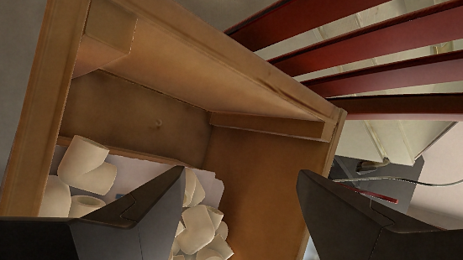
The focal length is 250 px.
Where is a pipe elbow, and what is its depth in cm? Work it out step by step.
Position in the image: (187, 238)
Edges: (185, 210), (200, 248)
Apparent span = sqrt((200 - 185)^2 + (248 - 210)^2) = 41 px
Actual span: about 5.0 cm
Depth = focal length * actual span / apparent span = 250 * 5.0 / 41 = 30.5 cm
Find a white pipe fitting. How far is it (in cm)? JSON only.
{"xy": [86, 158], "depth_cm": 23.0}
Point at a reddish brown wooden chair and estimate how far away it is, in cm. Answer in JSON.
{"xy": [460, 64], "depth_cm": 20.5}
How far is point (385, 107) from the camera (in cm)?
32.8
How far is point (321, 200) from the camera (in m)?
0.090
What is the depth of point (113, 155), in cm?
27.5
